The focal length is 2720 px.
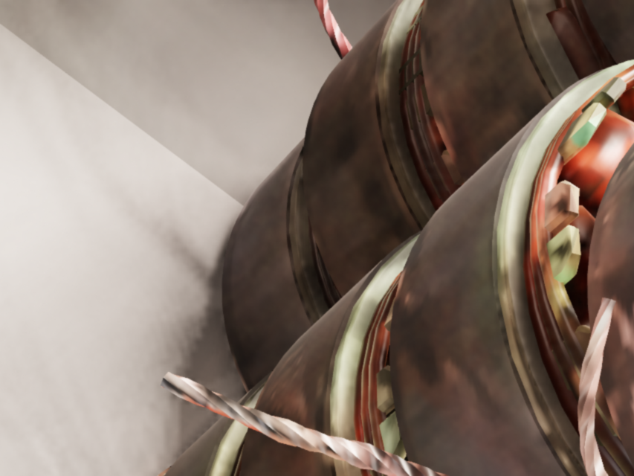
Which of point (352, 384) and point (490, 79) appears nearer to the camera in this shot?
point (352, 384)

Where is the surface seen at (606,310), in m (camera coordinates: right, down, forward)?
(0.045, 0.011, 0.421)

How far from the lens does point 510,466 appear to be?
18.43 inches

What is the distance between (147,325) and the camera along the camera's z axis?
0.701m

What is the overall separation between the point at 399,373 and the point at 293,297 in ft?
0.590

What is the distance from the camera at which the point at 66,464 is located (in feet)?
2.199

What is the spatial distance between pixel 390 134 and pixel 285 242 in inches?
2.40

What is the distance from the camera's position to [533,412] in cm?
46.1

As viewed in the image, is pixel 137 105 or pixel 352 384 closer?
pixel 352 384

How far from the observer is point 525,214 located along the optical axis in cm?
47.6

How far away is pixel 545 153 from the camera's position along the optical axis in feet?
1.589

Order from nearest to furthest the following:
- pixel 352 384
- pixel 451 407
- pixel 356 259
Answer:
pixel 451 407, pixel 352 384, pixel 356 259

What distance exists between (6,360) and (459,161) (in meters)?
0.137

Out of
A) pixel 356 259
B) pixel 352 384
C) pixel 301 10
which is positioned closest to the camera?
pixel 352 384

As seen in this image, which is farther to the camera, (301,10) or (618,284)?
(301,10)

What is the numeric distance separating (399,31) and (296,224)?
0.202 feet

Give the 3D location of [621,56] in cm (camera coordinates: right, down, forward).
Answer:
(6.3, -3.7, 56.3)

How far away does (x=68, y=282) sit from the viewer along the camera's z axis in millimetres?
696

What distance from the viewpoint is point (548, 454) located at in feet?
1.508

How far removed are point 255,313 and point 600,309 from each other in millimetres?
275

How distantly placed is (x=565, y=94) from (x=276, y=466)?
0.093 metres

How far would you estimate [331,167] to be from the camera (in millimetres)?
650

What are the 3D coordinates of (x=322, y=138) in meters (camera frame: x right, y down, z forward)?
(0.001, -0.024, 0.657)
